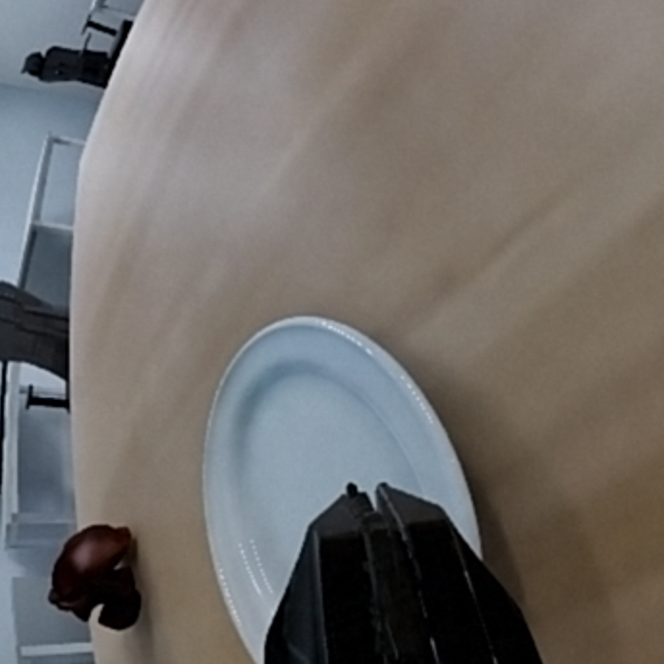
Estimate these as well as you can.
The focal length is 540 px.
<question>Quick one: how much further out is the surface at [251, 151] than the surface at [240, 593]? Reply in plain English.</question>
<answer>by 10.6 cm</answer>
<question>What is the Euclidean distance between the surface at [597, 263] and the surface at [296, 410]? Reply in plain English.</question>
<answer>Roughly 13.0 cm.</answer>
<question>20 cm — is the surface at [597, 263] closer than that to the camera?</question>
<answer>Yes.</answer>
